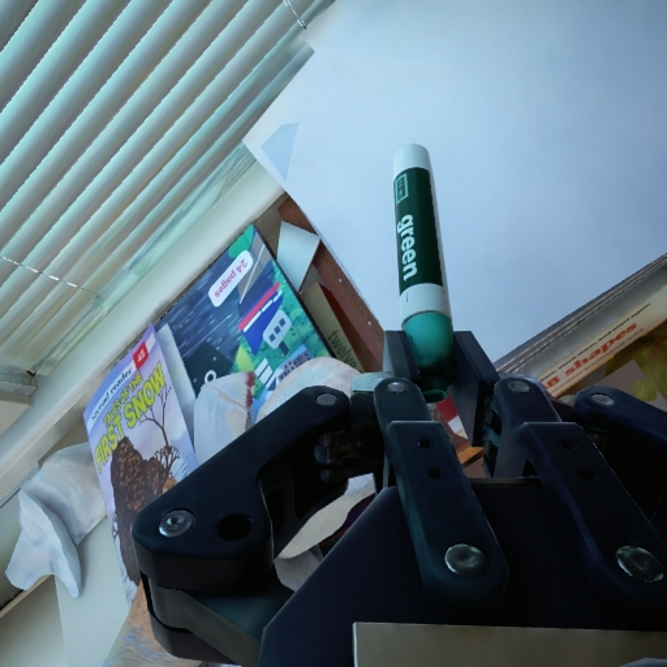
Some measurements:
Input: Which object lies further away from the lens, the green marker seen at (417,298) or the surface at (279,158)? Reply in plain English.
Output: The surface at (279,158) is further away.
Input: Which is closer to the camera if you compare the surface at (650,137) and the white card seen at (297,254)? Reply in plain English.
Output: The nearer one is the surface at (650,137).
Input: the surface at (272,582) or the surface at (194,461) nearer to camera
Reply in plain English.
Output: the surface at (272,582)
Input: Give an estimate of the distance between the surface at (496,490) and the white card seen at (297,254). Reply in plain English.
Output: The distance is about 34.0 cm.
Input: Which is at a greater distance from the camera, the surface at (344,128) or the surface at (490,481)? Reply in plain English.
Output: It's the surface at (344,128).
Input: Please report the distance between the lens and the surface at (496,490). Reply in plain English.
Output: The surface at (496,490) sits about 9.3 cm away.
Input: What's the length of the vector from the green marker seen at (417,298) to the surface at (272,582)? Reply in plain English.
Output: Close to 10.9 cm.
